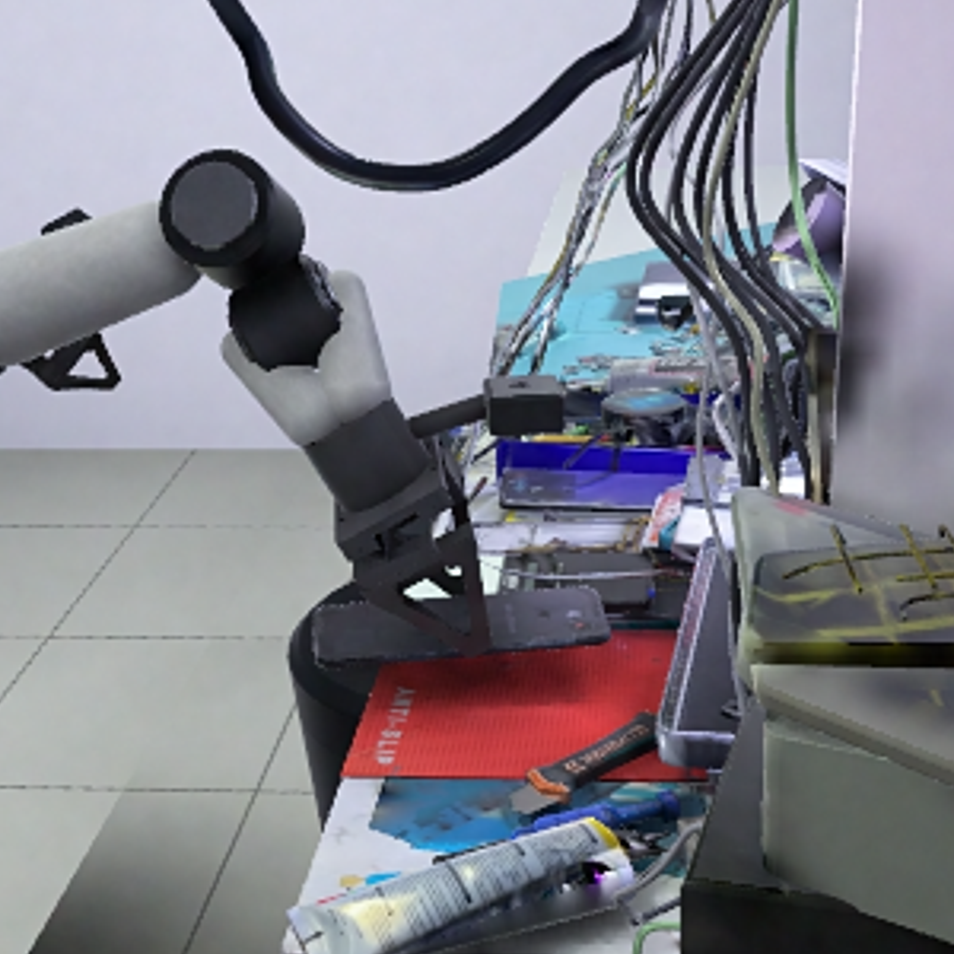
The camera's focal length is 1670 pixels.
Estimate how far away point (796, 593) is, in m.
0.550
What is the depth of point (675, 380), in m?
1.360
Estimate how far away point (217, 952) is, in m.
1.975
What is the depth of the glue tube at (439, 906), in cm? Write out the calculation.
True span ≈ 14.8 cm
Edge pixels: (299, 945), (626, 855)
Span in the image = √((626 - 299)² + (945 - 855)²) = 339 px
Distance = focal length × true span / span in the image = 1670 × 14.8 / 339 = 72.9 cm
